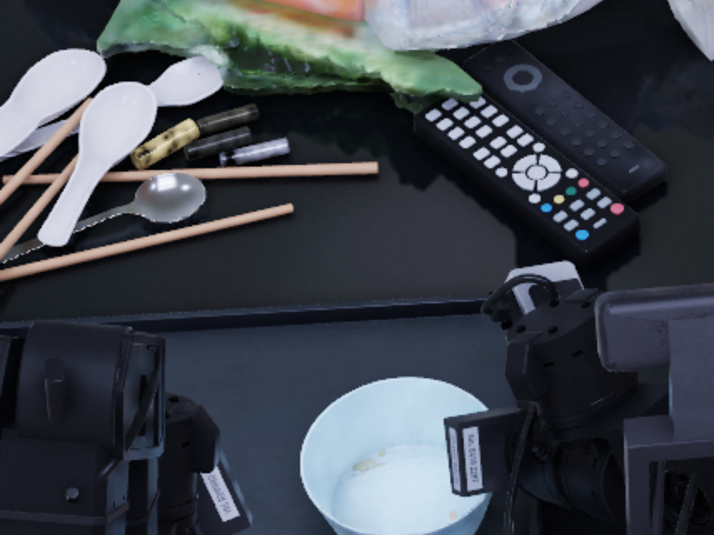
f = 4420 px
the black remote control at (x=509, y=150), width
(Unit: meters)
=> Somewhere near 0.05 m.
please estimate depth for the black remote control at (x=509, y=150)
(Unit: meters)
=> That's 2.77 m.
